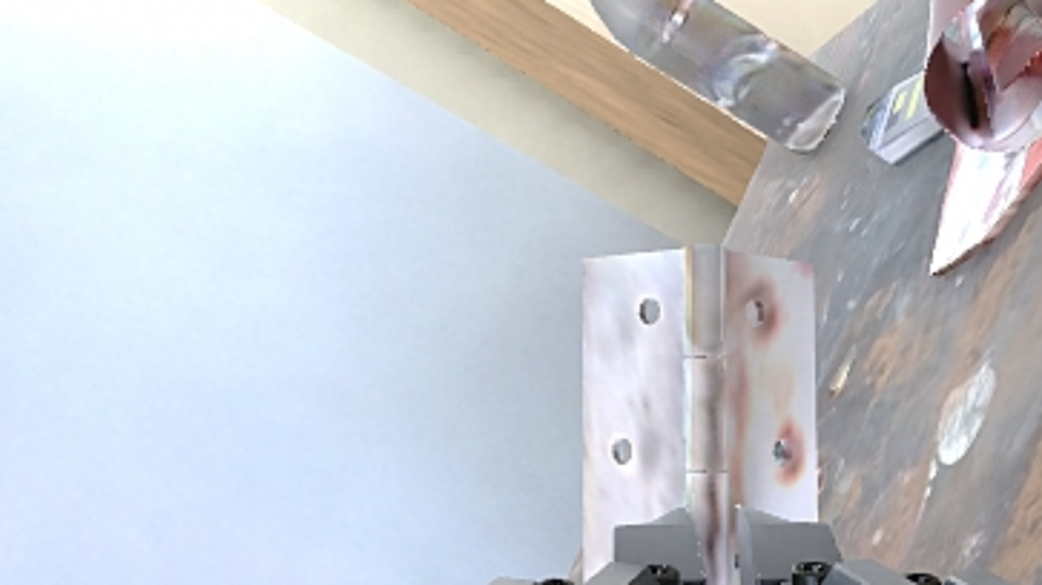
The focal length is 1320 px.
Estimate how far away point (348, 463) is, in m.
2.104
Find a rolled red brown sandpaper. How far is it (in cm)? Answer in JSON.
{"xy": [971, 81], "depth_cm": 69.1}
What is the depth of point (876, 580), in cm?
14.9
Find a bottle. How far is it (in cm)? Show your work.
Location: (802, 113)
Edge pixels: (686, 85), (732, 11)
Apparent span = √((732 - 686)² + (85 - 11)²) = 87 px
Real span ≈ 6.3 cm
Distance = focal length × real span / apparent span = 1320 × 6.3 / 87 = 95.6 cm
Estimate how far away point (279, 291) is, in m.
2.099
